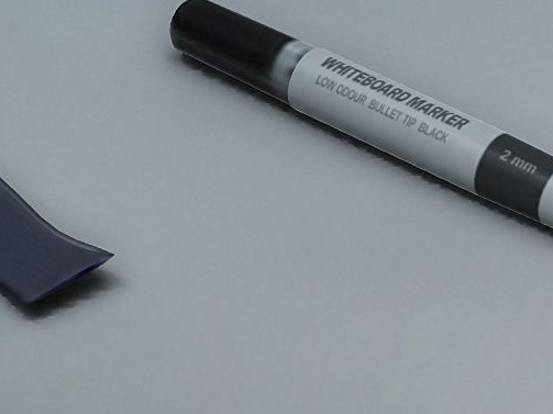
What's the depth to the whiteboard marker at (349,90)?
Roughly 84.3 cm.

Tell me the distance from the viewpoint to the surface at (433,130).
Roughly 82.9 cm.

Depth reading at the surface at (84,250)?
Roughly 79.2 cm.

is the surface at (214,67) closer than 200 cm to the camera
Yes.

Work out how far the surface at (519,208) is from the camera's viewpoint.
Roughly 81.8 cm.

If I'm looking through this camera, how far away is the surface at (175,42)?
Roughly 87.7 cm.

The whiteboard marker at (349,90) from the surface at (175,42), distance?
Roughly 6.0 cm.

